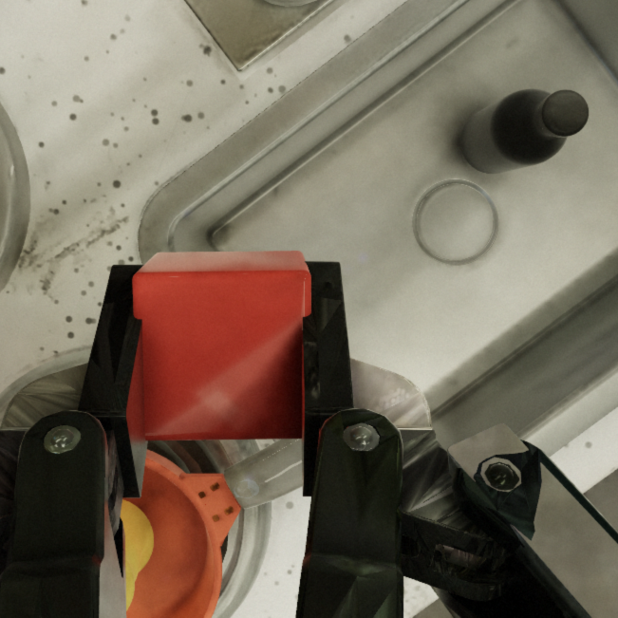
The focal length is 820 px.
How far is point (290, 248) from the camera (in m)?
0.408
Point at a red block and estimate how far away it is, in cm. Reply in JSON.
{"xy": [215, 387], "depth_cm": 13.9}
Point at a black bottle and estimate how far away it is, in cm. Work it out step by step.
Location: (522, 124)
Endpoints: (507, 95), (542, 163)
Size in the image = √((542 - 507)² + (163 - 95)²) = 76 px
Real size ≈ 3.1 cm
Depth = focal length · real size / size in the image = 820 · 3.1 / 76 = 33.4 cm
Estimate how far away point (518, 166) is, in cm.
35.0
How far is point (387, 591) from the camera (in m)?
0.091
